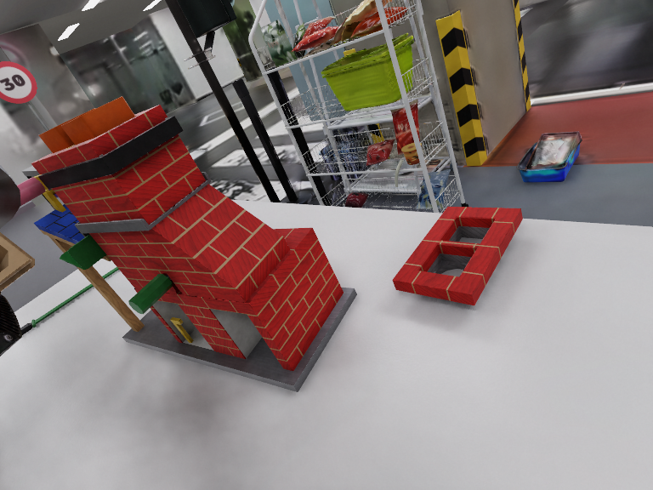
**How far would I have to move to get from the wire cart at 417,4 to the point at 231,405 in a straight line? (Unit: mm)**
My estimate is 1589 mm.

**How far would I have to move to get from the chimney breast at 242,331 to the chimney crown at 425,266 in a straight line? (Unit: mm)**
My estimate is 200 mm.

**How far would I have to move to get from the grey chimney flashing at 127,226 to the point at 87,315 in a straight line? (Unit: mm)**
My estimate is 439 mm.

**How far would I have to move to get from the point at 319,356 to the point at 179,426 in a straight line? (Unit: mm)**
My estimate is 153 mm.

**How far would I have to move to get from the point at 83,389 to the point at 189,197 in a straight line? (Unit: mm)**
My estimate is 328 mm.

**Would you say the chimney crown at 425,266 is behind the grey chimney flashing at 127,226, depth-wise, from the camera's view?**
Yes

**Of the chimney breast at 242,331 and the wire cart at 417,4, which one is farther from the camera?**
The more distant is the wire cart.

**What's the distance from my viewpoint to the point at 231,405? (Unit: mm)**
Estimated at 384 mm.

